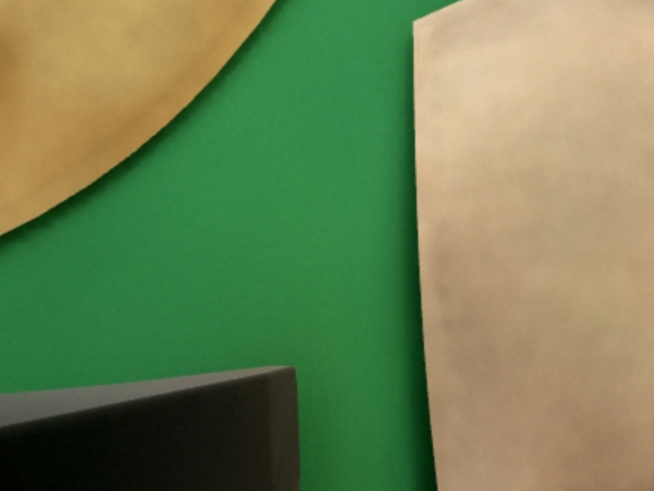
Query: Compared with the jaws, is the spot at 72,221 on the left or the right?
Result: left
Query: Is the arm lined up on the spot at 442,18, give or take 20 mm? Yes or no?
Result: no
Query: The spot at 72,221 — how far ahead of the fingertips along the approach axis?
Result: 32 mm
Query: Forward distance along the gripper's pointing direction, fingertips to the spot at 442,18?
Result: 44 mm
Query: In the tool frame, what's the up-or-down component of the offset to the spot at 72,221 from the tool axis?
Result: up: 13 mm
